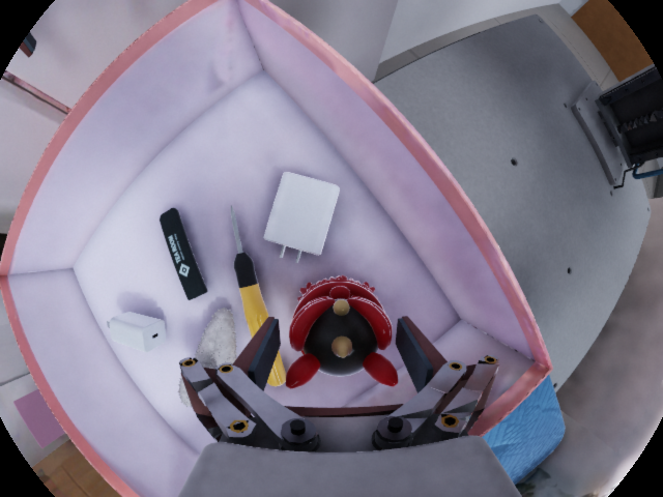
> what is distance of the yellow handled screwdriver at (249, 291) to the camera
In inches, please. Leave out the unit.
7.3
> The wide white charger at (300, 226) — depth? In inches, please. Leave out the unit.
6.9
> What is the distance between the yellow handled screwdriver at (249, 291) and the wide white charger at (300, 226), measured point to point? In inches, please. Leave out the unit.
2.5
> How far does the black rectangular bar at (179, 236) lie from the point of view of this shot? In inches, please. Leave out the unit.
7.5
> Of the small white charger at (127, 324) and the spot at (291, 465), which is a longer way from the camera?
small white charger at (127, 324)
